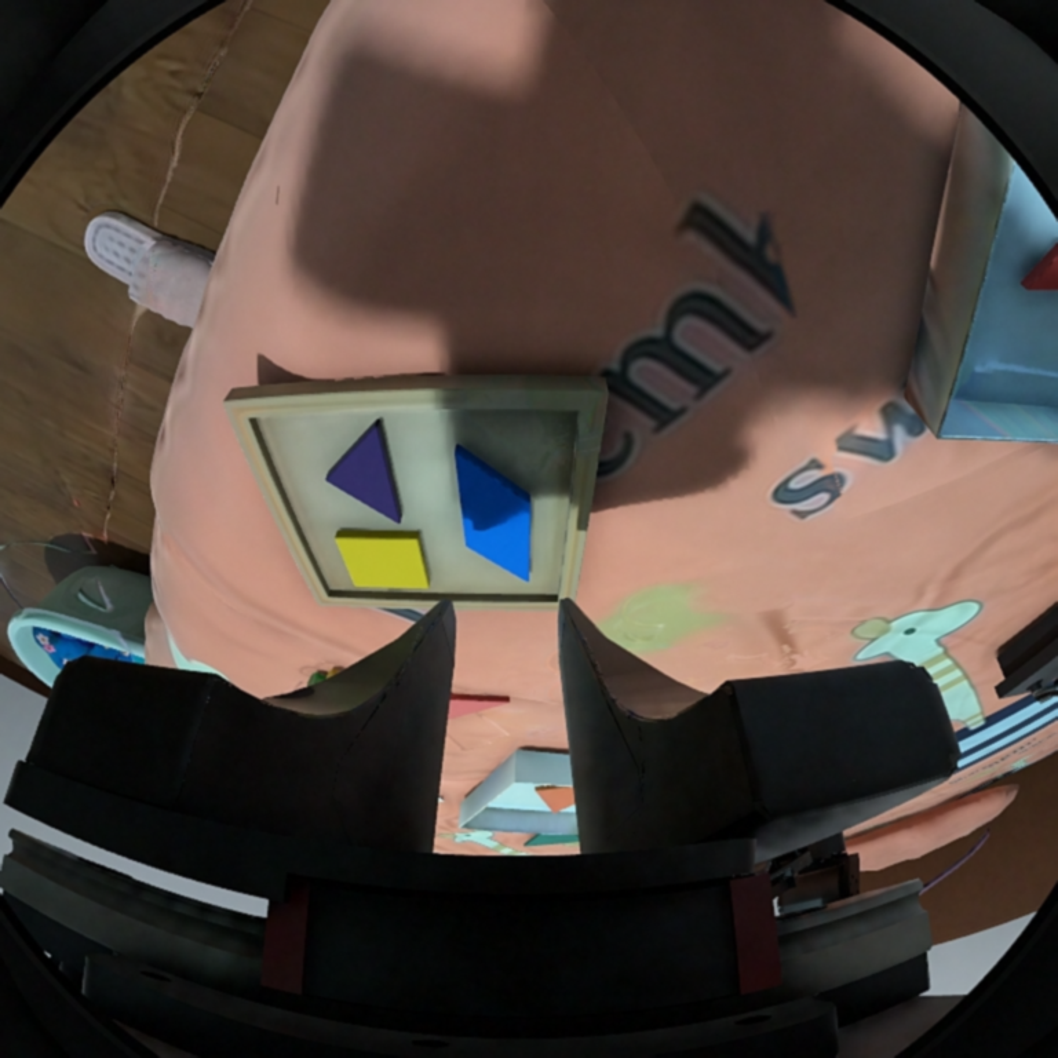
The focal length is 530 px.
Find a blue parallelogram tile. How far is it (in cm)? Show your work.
Location: (507, 528)
Edge pixels: (461, 516), (530, 508)
Size in the image = sqrt((530 - 461)**2 + (516 - 508)**2) = 69 px
Physical size ~ 2.2 cm
Depth = focal length * physical size / size in the image = 530 * 2.2 / 69 = 16.9 cm
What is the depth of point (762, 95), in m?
0.08
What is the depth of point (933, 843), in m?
0.92
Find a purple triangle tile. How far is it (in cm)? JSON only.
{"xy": [371, 473], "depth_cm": 15.2}
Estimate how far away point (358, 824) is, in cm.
6.3
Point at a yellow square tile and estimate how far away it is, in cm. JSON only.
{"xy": [401, 559], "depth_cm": 18.4}
